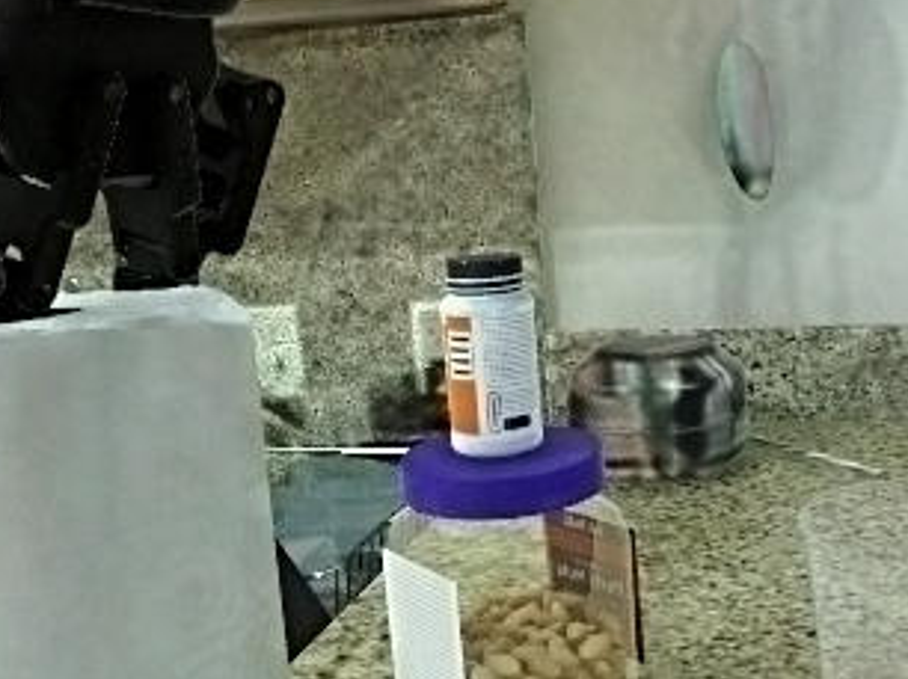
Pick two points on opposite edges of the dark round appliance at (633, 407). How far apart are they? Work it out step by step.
Real size ≈ 17.8 cm
Edges: (566, 407), (747, 407)
Apparent size = 747 - 566 = 181 px
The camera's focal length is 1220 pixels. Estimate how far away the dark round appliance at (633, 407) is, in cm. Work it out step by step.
Depth = focal length * real size / apparent size = 1220 * 17.8 / 181 = 120.0 cm
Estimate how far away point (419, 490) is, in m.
0.64
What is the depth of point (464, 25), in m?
1.34
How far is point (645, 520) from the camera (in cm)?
107.6
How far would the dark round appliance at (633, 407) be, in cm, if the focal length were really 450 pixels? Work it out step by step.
Depth = focal length * real size / apparent size = 450 * 17.8 / 181 = 44.3 cm
